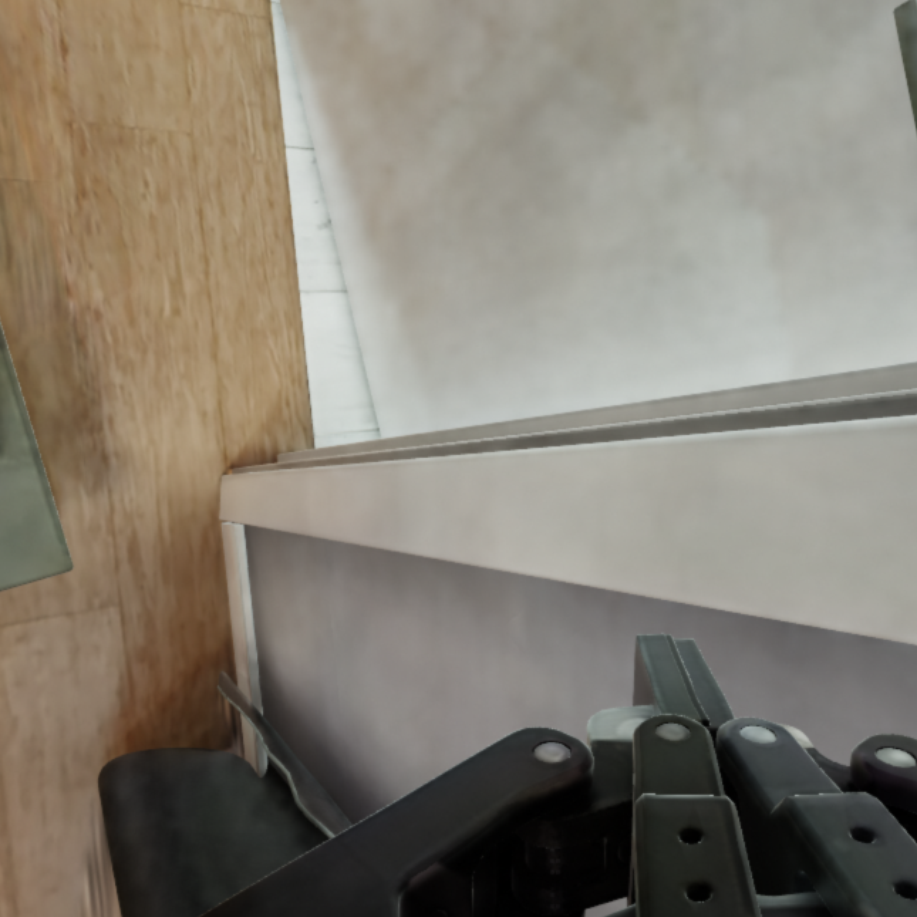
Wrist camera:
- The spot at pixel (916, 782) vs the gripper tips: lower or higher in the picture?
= lower
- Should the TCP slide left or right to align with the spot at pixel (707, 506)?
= right
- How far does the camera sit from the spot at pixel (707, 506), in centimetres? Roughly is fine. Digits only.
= 28
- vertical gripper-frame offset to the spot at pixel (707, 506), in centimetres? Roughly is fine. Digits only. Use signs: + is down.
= -1
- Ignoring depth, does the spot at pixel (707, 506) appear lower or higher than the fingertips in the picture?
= higher
